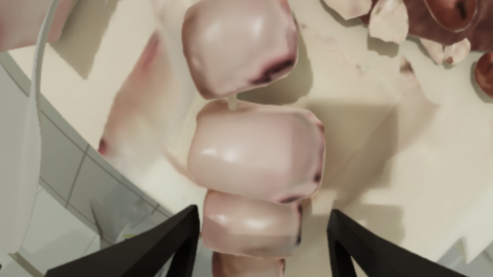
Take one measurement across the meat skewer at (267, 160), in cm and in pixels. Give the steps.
Physical size ≈ 4.9 cm
Edge pixels: (187, 165), (324, 158)
Size in the image = √((324 − 187)² + (165 − 158)²) = 137 px
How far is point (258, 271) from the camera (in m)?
0.112
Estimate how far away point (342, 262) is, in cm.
9.3
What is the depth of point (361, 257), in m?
0.072
